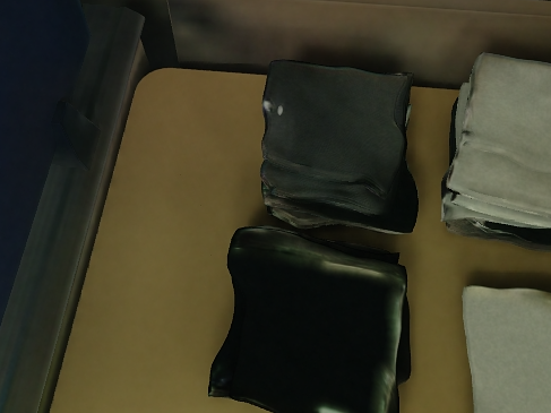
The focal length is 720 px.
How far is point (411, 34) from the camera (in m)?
0.863
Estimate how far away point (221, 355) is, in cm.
70.2
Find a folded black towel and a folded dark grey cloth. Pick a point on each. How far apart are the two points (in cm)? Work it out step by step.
Folded black towel: at (327, 350), depth ≈ 68.2 cm
Folded dark grey cloth: at (316, 154), depth ≈ 74.4 cm
Gap in the image plane ≈ 18.4 cm
Depth gap = 74.4 - 68.2 = 6.2 cm
Total distance = √(gap in the image plane² + depth gap²) = √(18.4² + 6.2²) = 19.4 cm
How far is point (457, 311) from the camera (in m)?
0.746
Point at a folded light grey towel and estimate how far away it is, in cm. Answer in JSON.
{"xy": [527, 152], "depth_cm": 69.4}
